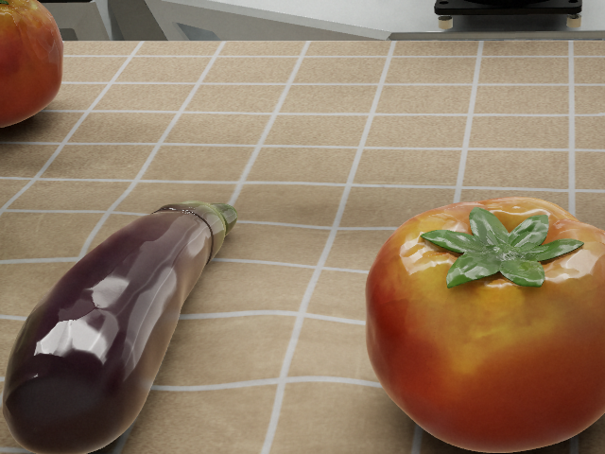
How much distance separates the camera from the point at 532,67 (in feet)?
2.276

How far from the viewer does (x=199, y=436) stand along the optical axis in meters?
0.434

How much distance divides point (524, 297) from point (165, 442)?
0.420 ft

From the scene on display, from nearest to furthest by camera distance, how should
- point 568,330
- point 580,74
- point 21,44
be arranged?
point 568,330
point 21,44
point 580,74

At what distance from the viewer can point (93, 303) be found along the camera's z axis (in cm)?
42.5

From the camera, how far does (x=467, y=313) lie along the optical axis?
381 millimetres

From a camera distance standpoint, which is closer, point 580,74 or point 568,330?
point 568,330

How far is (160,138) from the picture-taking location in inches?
25.31

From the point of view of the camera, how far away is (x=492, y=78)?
685 millimetres

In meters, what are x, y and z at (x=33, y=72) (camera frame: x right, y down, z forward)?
(-0.127, -0.073, 0.641)

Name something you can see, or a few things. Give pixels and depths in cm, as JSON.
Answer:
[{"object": "red tomato", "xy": [516, 342], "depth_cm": 37.8}, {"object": "purple eggplant", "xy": [56, 375], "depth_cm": 40.1}]

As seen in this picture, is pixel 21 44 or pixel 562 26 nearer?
pixel 21 44

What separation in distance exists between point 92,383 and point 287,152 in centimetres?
23.8

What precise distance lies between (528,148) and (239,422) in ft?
0.755

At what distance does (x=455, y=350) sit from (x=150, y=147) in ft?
0.940

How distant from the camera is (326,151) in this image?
0.618m

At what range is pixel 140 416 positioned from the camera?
0.446m

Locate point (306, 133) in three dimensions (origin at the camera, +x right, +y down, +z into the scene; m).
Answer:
(0.002, -0.044, 0.638)
